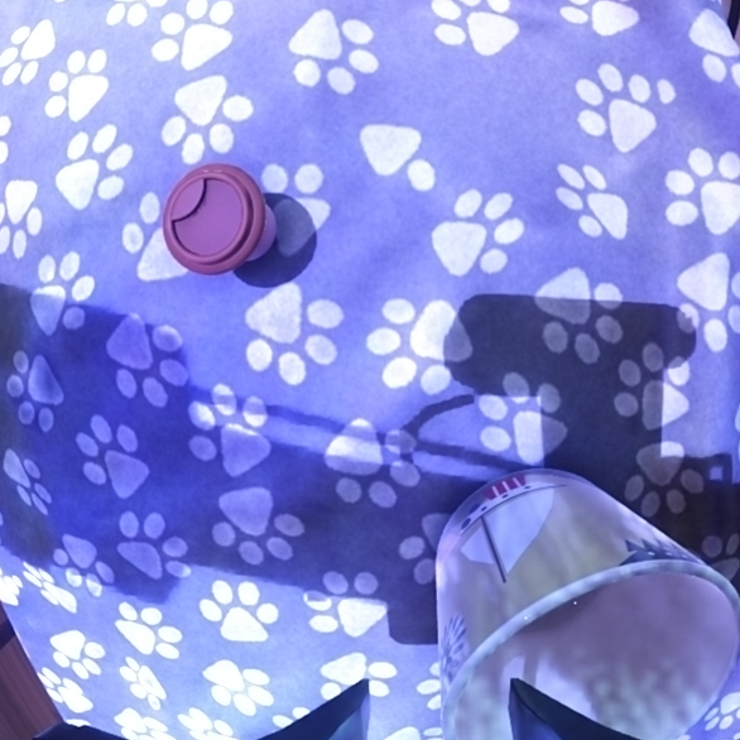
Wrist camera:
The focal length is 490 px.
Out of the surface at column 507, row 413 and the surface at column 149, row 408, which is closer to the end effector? I'd say the surface at column 507, row 413.
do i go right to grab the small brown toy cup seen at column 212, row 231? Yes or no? No.
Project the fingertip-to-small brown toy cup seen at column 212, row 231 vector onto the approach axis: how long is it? About 7 millimeters.
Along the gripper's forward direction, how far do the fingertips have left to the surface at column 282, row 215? Close to 41 millimeters.
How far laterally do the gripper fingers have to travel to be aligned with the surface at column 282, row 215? About 54 millimeters to the left, I think.
